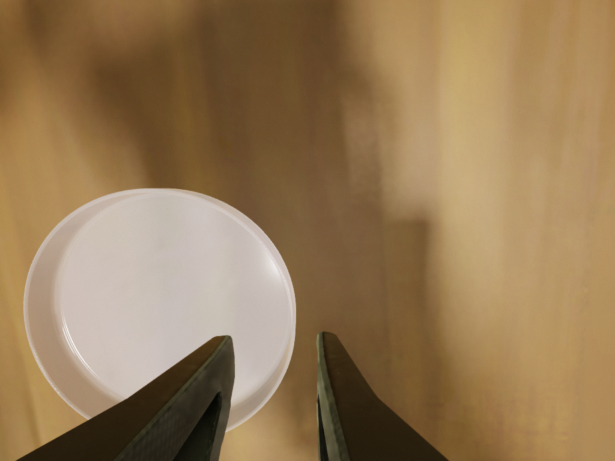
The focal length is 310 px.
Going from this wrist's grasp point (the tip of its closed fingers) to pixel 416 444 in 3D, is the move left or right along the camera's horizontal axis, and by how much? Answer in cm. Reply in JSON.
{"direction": "right", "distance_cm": 2.4}

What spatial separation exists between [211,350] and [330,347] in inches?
1.13

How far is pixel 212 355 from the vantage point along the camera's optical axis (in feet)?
0.235

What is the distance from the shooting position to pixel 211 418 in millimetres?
73

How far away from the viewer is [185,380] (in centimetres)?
5.9

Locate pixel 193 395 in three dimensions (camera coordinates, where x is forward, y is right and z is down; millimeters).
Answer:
(59, -22, 31)

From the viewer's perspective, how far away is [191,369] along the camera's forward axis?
6.4 centimetres

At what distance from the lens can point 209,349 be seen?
7.5 centimetres

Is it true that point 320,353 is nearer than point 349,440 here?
No

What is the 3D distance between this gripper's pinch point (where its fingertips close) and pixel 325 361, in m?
0.026

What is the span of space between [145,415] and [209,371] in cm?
2.0

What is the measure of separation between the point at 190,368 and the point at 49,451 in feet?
0.086

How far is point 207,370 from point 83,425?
0.024 metres

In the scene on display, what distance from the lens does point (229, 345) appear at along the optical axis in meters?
0.083

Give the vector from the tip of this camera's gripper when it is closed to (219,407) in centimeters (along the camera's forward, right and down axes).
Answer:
(-1.4, -1.2, 0.9)

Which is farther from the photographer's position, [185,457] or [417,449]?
[185,457]

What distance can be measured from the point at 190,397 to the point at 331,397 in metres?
0.026

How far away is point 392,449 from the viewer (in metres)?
0.040

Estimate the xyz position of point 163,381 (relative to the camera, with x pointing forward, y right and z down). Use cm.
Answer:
(5.9, -2.7, 2.9)

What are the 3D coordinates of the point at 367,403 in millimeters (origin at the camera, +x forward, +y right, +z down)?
(51, 10, 28)

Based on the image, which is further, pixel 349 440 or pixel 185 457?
pixel 185 457

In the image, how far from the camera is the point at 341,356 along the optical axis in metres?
0.070

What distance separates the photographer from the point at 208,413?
2.92 inches
